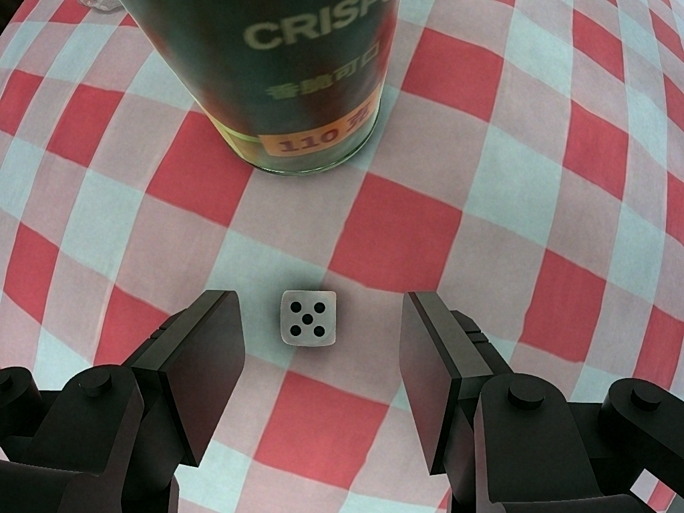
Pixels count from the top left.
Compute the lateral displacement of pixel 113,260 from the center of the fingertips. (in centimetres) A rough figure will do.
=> 9 cm to the left
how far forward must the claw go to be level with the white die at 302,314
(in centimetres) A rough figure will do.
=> Approx. 3 cm
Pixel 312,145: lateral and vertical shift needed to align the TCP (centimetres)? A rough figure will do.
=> 0 cm to the left, 4 cm up
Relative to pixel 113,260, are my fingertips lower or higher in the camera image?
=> Lower
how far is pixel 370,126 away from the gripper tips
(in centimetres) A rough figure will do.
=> Approx. 8 cm
